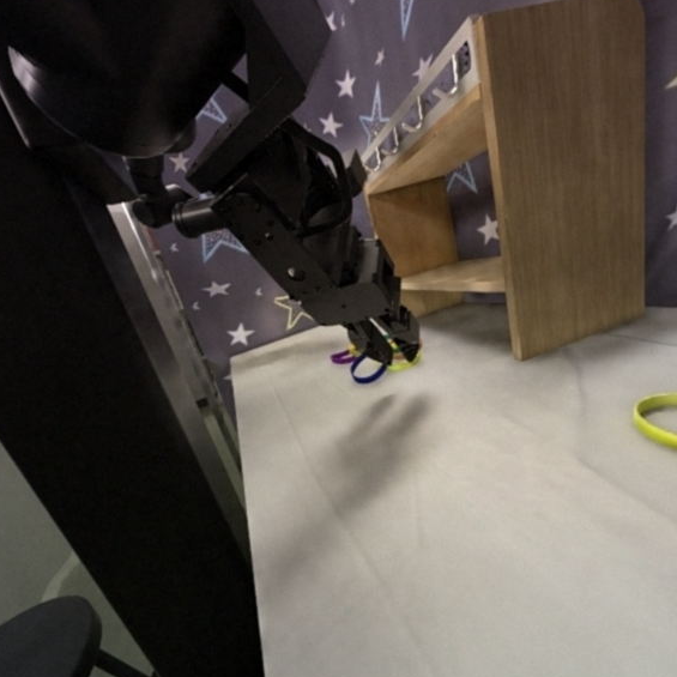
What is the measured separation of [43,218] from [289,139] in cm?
27.8

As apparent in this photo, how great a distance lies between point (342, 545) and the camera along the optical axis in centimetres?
20.3

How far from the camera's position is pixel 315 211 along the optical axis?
27.5 cm

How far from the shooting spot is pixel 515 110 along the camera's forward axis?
0.326 meters

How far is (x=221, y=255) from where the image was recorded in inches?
34.80

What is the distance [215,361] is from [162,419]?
0.535 meters

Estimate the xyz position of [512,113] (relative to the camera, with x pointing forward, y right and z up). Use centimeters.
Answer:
(32.5, 18.3, 23.8)

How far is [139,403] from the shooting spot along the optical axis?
1.097 feet

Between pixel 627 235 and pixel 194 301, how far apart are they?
0.937 meters

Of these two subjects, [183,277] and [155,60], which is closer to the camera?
[155,60]

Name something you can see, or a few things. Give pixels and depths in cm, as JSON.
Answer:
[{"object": "wooden peg rack", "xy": [566, 55], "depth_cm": 32.8}]

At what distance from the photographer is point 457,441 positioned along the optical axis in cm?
27.6

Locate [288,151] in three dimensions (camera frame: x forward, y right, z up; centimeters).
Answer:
(18.9, -3.2, 11.7)

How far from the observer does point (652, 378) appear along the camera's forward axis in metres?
0.290

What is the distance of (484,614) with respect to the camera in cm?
14.7

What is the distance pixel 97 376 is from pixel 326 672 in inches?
13.33

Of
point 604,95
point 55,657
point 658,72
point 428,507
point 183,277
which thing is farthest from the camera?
point 183,277

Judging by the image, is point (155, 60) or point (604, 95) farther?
point (604, 95)
